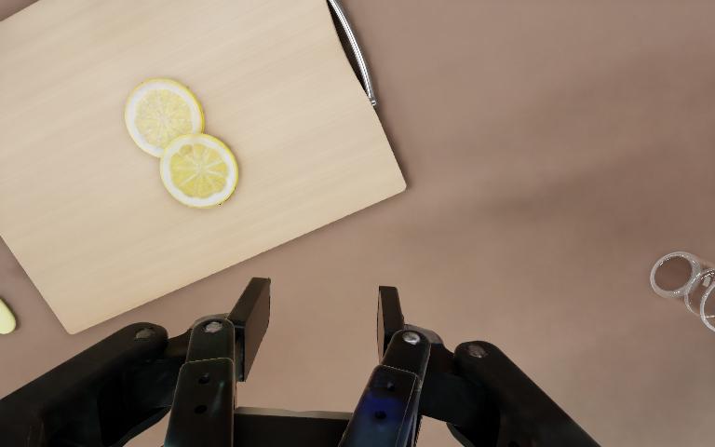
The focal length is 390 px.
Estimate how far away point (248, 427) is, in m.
0.085
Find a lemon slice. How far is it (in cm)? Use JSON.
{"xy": [173, 110], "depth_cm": 30.1}
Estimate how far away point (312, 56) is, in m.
0.294
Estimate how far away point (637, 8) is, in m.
0.296
